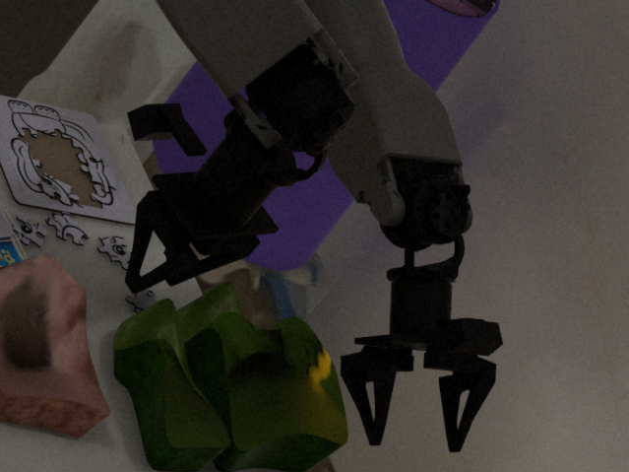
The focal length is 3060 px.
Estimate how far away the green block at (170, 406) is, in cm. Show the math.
Actual size ≈ 14.1 cm
Edges: (132, 316), (198, 471)
Apparent size = √((198 - 132)² + (471 - 316)²) = 168 px
Distance from the camera = focal length · actual size / apparent size = 3060 · 14.1 / 168 = 256.8 cm
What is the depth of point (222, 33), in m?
2.333
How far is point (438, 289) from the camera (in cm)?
284.5
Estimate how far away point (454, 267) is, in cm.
284.3
